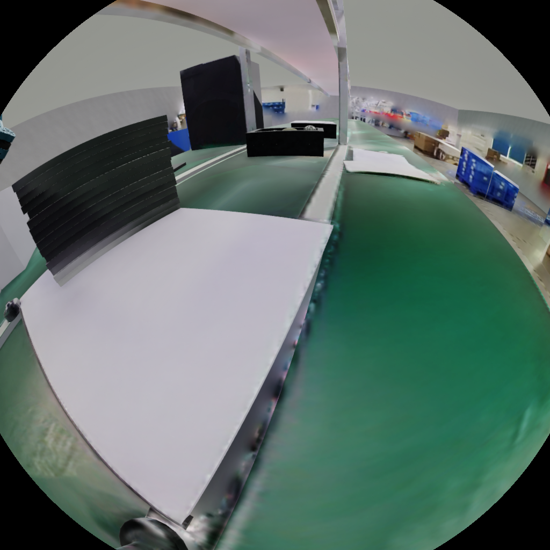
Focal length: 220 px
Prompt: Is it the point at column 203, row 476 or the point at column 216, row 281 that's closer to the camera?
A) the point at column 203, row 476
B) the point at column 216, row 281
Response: A

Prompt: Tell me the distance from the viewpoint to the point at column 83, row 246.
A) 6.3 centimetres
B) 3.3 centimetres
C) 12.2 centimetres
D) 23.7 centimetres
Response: D

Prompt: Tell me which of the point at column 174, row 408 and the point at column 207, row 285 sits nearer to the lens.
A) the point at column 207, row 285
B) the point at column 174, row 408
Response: B

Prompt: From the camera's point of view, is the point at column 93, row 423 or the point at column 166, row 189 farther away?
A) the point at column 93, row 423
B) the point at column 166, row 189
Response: B

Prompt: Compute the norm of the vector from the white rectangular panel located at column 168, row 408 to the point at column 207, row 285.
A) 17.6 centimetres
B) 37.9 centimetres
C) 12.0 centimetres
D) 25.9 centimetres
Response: C

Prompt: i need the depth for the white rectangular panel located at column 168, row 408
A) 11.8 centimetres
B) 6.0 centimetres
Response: A

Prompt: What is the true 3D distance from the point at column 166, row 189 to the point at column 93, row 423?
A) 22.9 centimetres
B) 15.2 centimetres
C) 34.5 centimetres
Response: C

